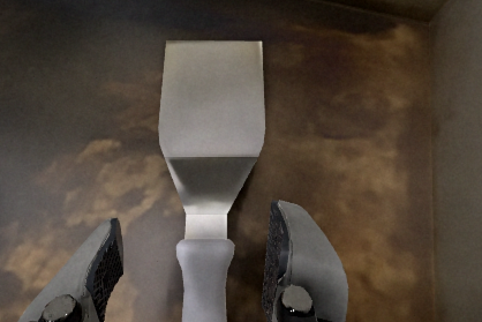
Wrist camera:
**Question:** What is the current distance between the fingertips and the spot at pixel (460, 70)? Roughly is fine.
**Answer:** 26 cm

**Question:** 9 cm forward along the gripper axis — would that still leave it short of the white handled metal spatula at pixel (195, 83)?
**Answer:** yep

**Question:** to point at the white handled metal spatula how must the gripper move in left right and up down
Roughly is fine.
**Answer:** 2 cm to the left, then 2 cm up

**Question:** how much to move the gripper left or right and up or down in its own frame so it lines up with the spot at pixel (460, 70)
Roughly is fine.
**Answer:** 22 cm to the right, then 4 cm up

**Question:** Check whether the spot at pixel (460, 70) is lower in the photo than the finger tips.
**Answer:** nope

